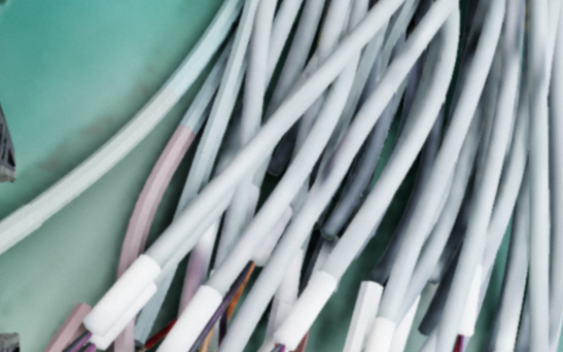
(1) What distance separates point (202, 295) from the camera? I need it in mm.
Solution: about 323 millimetres
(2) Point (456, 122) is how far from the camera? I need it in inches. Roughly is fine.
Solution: about 15 inches
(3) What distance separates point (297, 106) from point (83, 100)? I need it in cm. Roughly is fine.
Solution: about 7 centimetres
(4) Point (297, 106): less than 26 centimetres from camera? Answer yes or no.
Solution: no
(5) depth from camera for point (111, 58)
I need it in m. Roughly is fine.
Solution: about 0.36 metres
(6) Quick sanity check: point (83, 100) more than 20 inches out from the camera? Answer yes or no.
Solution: no
